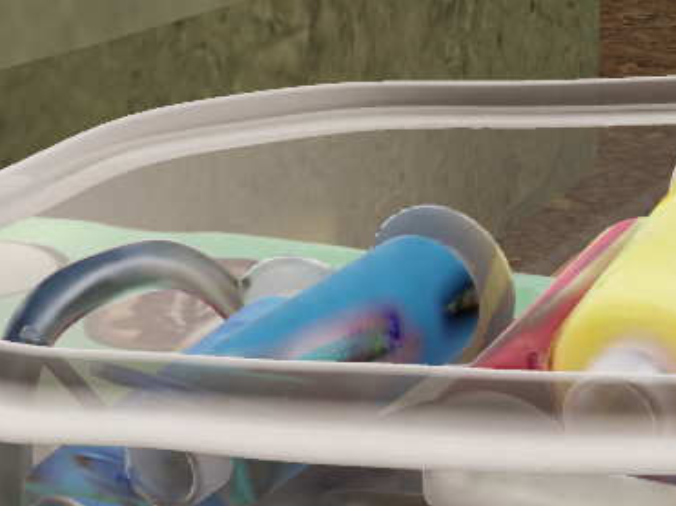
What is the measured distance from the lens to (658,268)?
0.655 feet

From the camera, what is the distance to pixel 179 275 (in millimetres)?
258

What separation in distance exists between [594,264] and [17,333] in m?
0.069

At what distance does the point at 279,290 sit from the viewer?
0.262m

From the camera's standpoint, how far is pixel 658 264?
0.201 m

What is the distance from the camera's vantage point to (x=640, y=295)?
19.4 centimetres

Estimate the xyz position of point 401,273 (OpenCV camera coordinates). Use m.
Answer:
(0.008, 0.003, 0.246)

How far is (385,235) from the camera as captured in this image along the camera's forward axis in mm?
266

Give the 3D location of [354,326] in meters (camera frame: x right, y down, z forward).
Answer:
(0.002, 0.009, 0.234)

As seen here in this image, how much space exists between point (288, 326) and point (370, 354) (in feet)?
0.037

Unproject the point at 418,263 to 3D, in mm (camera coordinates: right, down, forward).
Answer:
(10, 1, 250)

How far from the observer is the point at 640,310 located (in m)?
0.193

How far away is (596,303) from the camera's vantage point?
0.196 m

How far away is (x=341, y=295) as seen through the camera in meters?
0.238
